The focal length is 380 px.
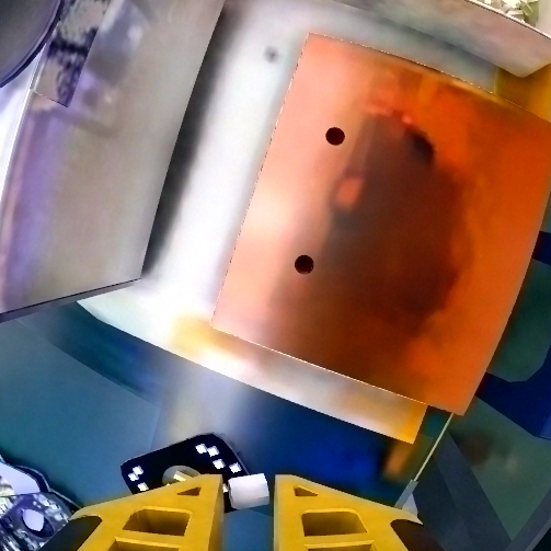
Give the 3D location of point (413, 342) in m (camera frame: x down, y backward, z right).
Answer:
(0.023, -0.128, 0.049)

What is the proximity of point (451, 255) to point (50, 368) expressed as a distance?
0.18 metres

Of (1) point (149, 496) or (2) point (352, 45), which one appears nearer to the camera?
(1) point (149, 496)

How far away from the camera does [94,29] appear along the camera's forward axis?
67mm

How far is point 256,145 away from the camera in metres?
0.14

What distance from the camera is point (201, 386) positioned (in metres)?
0.15

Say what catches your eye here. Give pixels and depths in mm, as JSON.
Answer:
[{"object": "flat rectangular block", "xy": [414, 290], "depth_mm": 126}]

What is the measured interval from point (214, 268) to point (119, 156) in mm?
57

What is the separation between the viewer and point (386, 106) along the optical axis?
121 millimetres

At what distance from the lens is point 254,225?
0.13m

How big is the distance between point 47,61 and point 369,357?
12.7 centimetres

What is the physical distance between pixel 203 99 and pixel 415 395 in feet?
0.45

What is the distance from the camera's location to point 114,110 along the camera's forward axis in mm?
90

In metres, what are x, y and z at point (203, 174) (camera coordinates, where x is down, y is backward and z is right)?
(-0.038, -0.140, -0.027)

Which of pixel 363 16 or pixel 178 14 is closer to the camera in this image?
pixel 178 14

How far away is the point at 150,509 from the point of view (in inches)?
2.35

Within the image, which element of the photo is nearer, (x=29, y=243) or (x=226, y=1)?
(x=29, y=243)

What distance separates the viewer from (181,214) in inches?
5.60
